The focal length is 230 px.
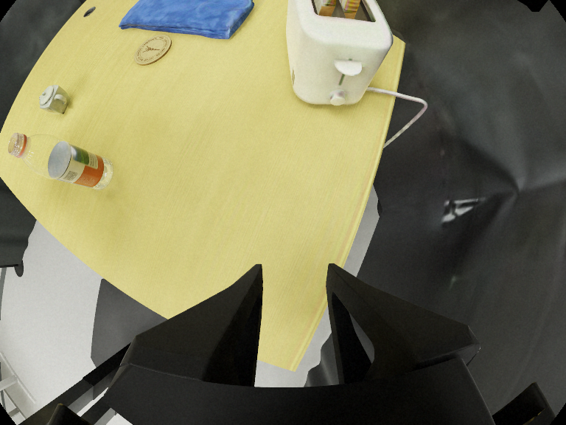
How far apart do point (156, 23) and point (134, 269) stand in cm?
53.6

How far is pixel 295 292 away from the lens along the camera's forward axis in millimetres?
354

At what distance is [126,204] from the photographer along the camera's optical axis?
35.5cm

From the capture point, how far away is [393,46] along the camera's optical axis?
1.337ft

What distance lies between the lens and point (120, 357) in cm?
63.9

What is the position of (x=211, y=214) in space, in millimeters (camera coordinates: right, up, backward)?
(-112, -3, -360)

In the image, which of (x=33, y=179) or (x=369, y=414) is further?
(x=33, y=179)

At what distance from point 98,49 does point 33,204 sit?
17.19 inches

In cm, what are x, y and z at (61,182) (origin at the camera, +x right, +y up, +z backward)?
(-48.9, 6.6, -35.2)

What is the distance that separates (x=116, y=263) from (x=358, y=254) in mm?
1016

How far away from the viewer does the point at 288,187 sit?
368 millimetres

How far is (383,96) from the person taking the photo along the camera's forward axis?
0.392 meters

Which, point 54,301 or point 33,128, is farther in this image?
point 54,301

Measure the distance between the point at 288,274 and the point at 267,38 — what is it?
459mm

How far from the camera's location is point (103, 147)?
362 millimetres

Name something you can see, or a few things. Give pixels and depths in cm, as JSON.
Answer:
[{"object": "toaster power cord", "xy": [390, 140], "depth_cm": 60.7}, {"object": "brown coaster", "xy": [155, 46], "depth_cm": 38.0}, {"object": "clear water bottle", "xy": [33, 153], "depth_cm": 17.1}]

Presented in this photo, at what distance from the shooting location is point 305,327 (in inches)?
13.74

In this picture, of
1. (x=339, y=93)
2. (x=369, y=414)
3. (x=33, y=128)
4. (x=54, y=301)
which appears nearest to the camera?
(x=369, y=414)
